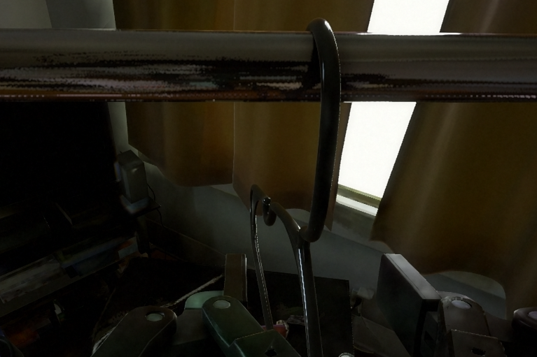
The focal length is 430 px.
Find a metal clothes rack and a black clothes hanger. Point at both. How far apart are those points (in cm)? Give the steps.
Metal clothes rack: at (1, 64), depth ≈ 13.8 cm
Black clothes hanger: at (306, 274), depth ≈ 19.5 cm
Gap in the image plane ≈ 12.9 cm
Depth gap = 19.5 - 13.8 = 5.7 cm
Straight-line distance = sqrt(gap in the image plane^2 + depth gap^2) = sqrt(12.9^2 + 5.7^2) = 14.1 cm
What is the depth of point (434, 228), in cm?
126.3
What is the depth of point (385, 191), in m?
1.37
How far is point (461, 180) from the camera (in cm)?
113.6
